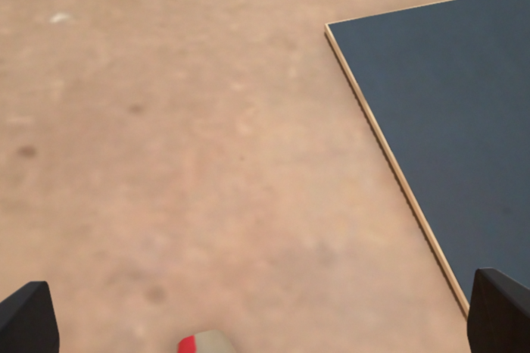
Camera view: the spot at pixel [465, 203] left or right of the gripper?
right
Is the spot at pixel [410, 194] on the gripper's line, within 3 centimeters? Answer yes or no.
no
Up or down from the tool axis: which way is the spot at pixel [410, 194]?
down
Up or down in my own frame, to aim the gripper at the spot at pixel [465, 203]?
down
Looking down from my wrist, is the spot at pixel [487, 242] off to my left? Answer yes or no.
no
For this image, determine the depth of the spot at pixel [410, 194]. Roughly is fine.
23 centimeters
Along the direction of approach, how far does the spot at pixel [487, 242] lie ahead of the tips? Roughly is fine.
9 centimeters
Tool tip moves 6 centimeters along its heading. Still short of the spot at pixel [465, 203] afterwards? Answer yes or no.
yes
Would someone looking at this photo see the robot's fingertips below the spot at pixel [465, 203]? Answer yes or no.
yes
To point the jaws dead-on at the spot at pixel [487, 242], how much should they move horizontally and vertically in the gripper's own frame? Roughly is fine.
right 8 centimeters; down 6 centimeters
